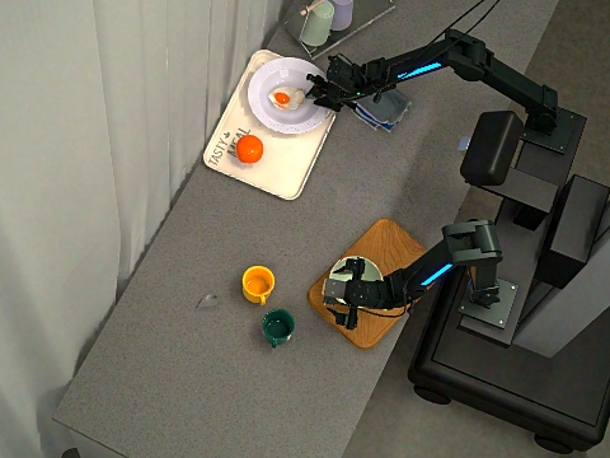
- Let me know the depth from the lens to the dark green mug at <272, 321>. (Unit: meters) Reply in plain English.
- The estimated depth of the dark green mug at <272, 321> from the camera is 2.98 meters.
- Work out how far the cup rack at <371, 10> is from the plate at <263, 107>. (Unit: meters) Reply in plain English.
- Going straight from the cup rack at <371, 10> to the plate at <263, 107> covers 0.44 meters.
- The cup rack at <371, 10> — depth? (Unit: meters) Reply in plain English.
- Looking through the camera, the cup rack at <371, 10> is about 3.32 meters away.
